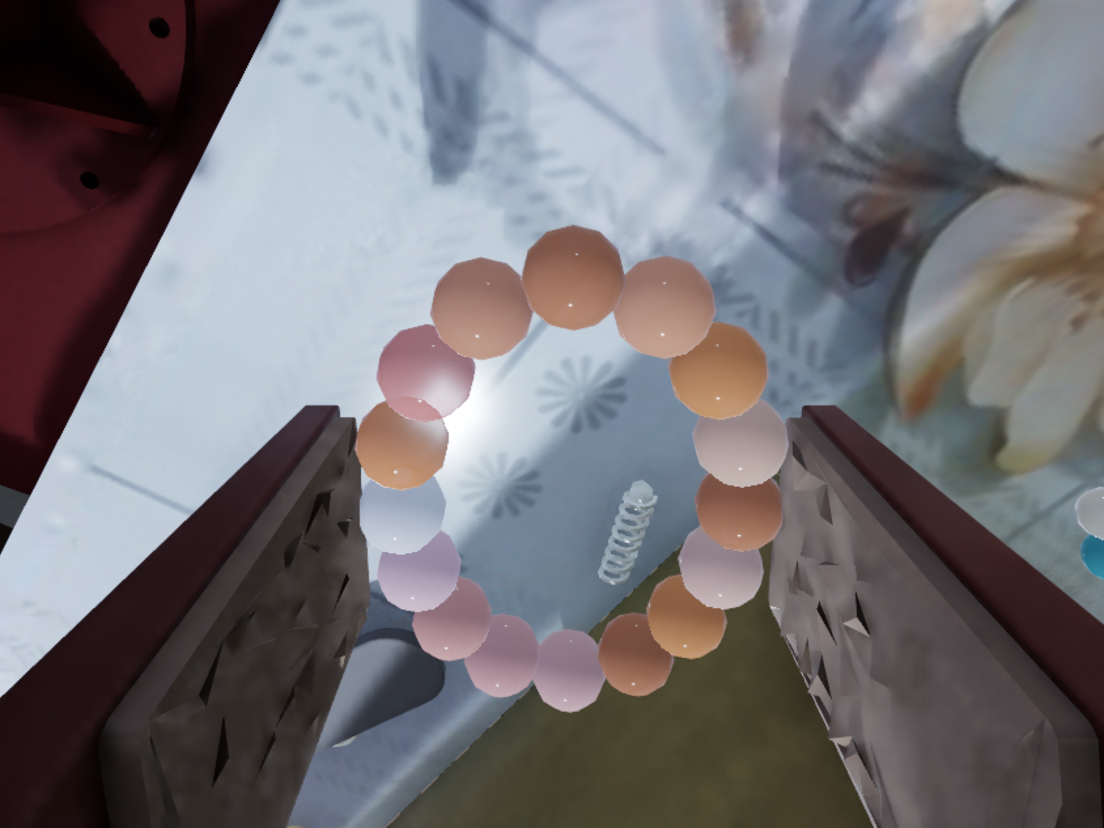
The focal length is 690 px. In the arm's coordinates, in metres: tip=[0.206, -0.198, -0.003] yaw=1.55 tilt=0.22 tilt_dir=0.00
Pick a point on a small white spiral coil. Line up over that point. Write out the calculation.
Small white spiral coil: at (640, 488)
Going straight down, the gripper lands at: (560, 316)
Error right in the picture ≈ 0.015 m
Error up in the picture ≈ -0.033 m
Picture right, in the arm's axes = (cos(yaw), sin(yaw)) = (cos(1.55), sin(1.55)) = (0.021, 1.000)
Picture up, in the arm's axes = (-sin(yaw), cos(yaw)) = (-1.000, 0.021)
Move = error right × picture right + error up × picture up = 0.015 × (0.021, 1.000) + (-0.033) × (-1.000, 0.021) = (0.033, 0.014) m
Goal = tip + move = (0.206, -0.198) + (0.033, 0.014) = (0.239, -0.184) m
Length of the move = √(0.033² + 0.014²) = 0.036 m
Lined up before moving (within 0.02 m)? 0.036 ≥ 0.02, so no
